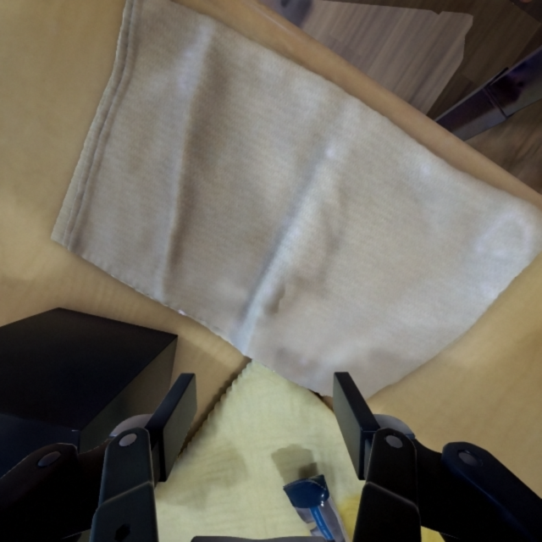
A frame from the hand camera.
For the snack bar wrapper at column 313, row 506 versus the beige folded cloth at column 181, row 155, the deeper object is the snack bar wrapper.
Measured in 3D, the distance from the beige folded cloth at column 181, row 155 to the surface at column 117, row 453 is 18.0 centimetres.
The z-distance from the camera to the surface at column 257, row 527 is 23.9 centimetres.
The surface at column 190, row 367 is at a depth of 22.8 centimetres.
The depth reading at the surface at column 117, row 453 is 6.8 centimetres.
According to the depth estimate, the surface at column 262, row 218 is 19.4 centimetres from the camera.
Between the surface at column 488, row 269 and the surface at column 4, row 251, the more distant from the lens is the surface at column 4, row 251.
